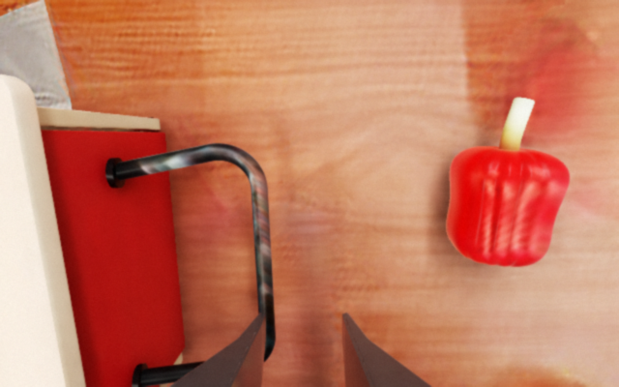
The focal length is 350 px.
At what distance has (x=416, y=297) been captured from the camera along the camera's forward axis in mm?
202

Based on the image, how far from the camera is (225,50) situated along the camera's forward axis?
7.27 inches

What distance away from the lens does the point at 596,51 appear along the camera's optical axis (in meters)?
0.177

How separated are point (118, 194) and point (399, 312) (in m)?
0.158

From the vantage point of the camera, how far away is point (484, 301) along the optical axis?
20.0 centimetres

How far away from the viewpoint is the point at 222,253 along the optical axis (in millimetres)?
203

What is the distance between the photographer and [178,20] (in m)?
0.183

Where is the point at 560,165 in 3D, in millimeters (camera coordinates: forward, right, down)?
(149, 105, -12)

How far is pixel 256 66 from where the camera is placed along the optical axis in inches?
7.29

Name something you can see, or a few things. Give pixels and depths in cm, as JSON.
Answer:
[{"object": "red toy bell pepper", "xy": [490, 197], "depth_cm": 15.3}]

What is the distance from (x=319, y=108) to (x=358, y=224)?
6.7 cm

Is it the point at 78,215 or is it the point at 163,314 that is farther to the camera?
the point at 163,314

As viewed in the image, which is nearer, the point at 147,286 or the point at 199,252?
the point at 147,286

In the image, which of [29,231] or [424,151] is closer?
[29,231]

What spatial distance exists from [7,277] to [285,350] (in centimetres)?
14.8

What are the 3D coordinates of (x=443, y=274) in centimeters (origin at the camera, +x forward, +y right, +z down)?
(19.9, 7.5, 4.5)

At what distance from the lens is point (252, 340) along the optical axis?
13.2 cm

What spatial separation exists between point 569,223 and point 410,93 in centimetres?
11.1
